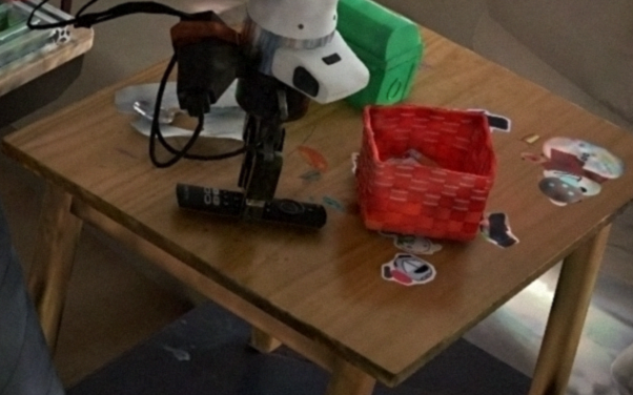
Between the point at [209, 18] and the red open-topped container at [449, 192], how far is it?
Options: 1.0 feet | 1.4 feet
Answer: 1.0 feet
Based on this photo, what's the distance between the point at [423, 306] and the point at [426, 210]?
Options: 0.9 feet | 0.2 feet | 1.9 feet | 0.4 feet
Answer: 0.4 feet
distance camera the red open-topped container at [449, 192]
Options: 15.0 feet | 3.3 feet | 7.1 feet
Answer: 7.1 feet
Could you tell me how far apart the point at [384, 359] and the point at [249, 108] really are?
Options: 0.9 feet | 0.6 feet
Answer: 0.9 feet
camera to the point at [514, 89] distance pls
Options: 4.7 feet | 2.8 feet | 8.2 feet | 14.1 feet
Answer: 8.2 feet
